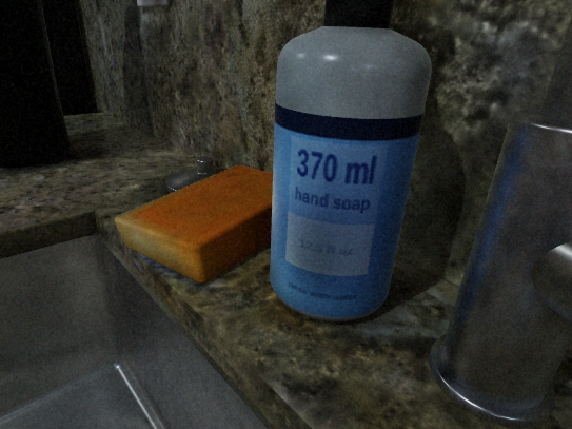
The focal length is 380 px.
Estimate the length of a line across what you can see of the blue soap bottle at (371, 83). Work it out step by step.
Actual size ≈ 5.9 cm
Opposite edges: (277, 67), (427, 93)
Size in pixels = sqrt((427 - 277)^2 + (93 - 67)^2) = 152 px
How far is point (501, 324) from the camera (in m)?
0.128
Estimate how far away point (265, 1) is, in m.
0.273
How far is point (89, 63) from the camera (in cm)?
60.8
